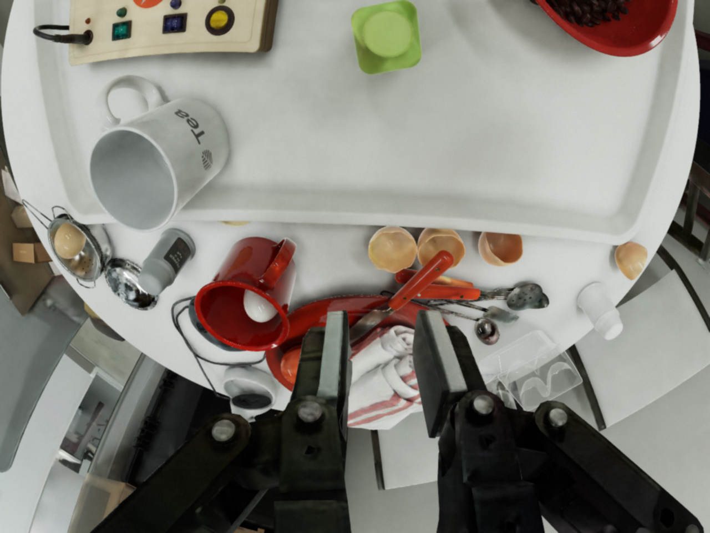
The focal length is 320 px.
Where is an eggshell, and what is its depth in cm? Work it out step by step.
Location: (397, 250)
Opposite edges: (370, 258), (414, 239)
Span in pixels = sqrt((414 - 370)**2 + (258 - 239)**2) = 48 px
Actual span ~ 4.5 cm
Distance from the camera = focal length * actual span / span in pixels = 320 * 4.5 / 48 = 30.0 cm
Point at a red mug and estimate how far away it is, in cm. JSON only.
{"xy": [244, 261], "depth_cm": 28.1}
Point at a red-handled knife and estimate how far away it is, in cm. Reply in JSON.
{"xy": [432, 266], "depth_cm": 27.8}
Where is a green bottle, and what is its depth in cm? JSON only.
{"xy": [388, 31], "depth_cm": 10.9}
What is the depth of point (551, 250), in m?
0.317
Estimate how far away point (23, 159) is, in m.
0.250
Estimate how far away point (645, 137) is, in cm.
21.6
